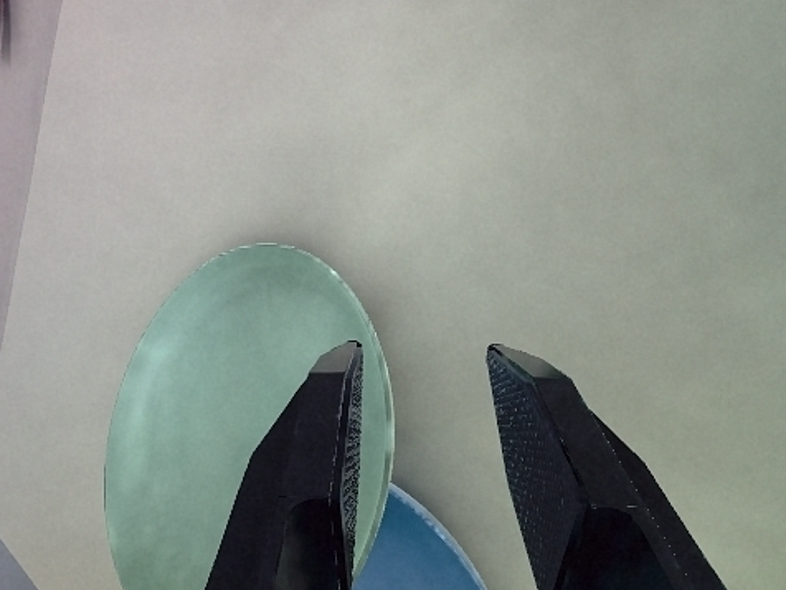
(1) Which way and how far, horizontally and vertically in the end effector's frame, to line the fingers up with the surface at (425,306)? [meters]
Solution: Move 0.007 m to the right and 0.038 m down.
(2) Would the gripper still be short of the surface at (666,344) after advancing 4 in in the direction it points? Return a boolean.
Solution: false
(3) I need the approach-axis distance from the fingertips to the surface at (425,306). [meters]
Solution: 0.097 m.
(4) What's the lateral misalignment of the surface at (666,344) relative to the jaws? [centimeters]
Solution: Approximately 9.8 cm to the right.
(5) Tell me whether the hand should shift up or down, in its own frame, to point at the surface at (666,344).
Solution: In the gripper's frame, the vertical direction toward the surface at (666,344) is down.
